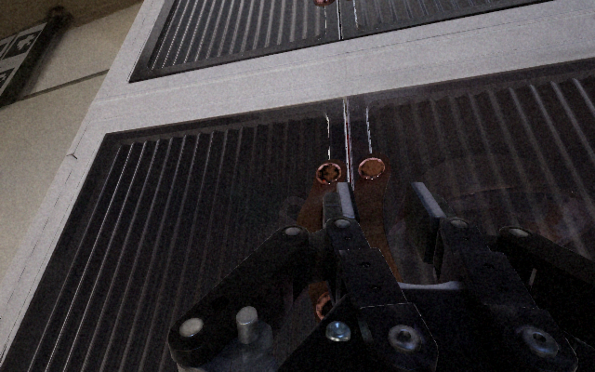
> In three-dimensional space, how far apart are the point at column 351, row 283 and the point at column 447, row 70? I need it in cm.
about 18.8 centimetres
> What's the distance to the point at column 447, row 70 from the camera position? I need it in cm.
about 21.8 centimetres
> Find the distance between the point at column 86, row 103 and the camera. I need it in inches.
about 42.3 inches
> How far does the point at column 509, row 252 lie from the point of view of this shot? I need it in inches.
about 4.3 inches
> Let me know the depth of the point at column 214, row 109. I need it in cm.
about 25.4 centimetres
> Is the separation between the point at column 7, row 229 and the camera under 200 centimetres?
yes
